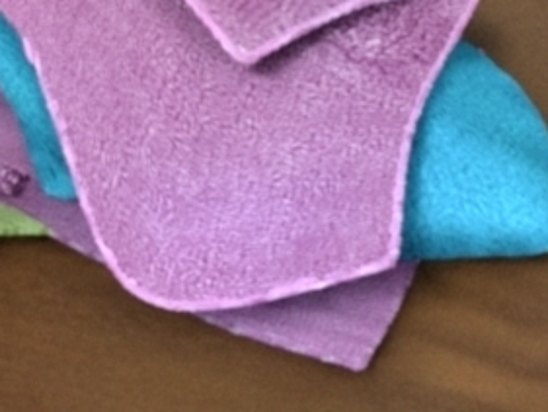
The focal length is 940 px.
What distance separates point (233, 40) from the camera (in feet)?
1.073

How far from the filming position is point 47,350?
328mm

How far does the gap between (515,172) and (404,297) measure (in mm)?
64

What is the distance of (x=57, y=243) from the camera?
1.168 feet

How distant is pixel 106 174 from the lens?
0.326 meters

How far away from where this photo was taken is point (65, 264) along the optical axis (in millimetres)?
351

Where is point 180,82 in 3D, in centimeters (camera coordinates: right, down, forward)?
(-3.4, -4.5, 33.6)

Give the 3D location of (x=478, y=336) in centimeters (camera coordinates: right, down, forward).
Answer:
(7.4, 4.7, 35.5)

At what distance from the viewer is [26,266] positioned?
348mm

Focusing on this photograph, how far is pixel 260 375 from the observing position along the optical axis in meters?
0.334

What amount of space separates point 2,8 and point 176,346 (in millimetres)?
138

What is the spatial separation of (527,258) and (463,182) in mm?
47

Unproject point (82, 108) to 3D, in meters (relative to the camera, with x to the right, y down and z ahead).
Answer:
(-0.068, -0.035, 0.328)

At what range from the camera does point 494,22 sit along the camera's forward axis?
468mm

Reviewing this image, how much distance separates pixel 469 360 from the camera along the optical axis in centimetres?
34.8
